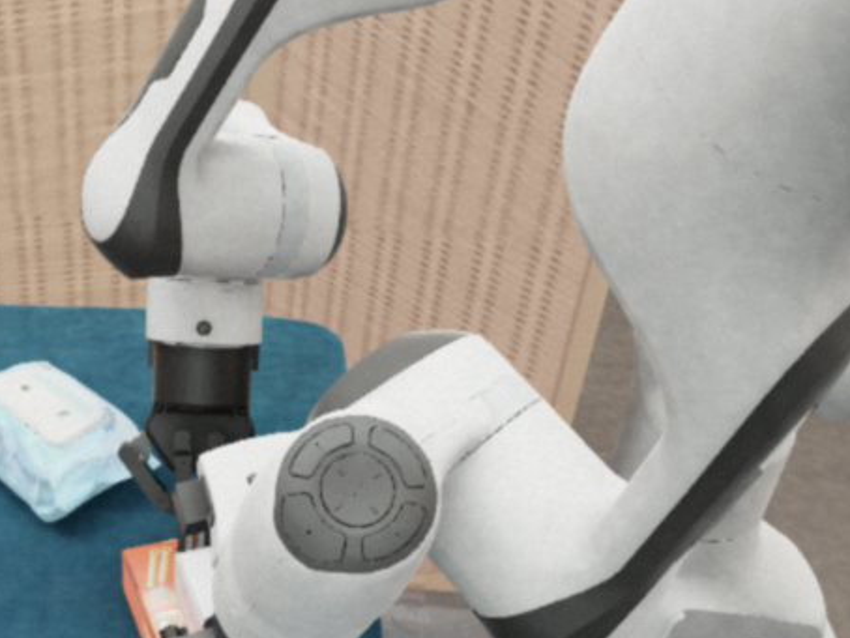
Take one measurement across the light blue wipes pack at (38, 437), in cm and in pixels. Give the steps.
Real size: about 11.1 cm
Edges: (0, 477), (87, 389)
Size in pixels = sqrt((87 - 0)^2 + (477 - 389)^2) = 124 px
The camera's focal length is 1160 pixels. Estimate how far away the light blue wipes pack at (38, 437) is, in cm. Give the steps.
Depth = focal length * real size / size in pixels = 1160 * 11.1 / 124 = 103.8 cm
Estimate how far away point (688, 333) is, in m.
0.40
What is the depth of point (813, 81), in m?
0.32
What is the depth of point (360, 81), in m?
1.42
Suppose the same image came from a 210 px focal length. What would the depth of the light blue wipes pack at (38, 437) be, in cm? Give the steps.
Depth = focal length * real size / size in pixels = 210 * 11.1 / 124 = 18.8 cm
